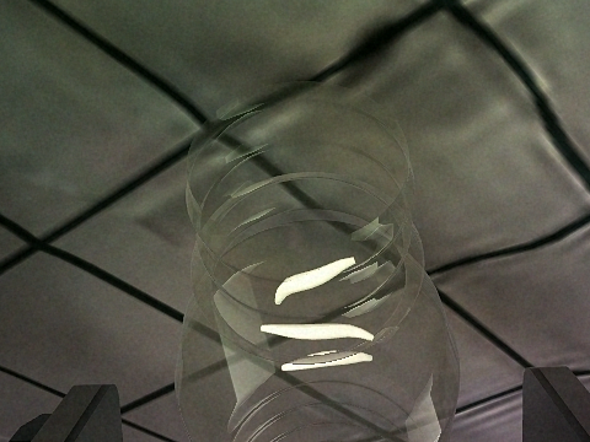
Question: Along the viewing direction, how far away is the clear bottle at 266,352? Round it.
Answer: 9cm

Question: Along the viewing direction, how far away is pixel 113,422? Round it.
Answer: 15cm

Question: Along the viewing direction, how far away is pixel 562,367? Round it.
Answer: 14cm

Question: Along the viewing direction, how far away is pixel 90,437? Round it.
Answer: 13cm

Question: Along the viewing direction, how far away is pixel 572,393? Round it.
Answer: 13cm

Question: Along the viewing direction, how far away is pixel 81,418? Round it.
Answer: 13cm

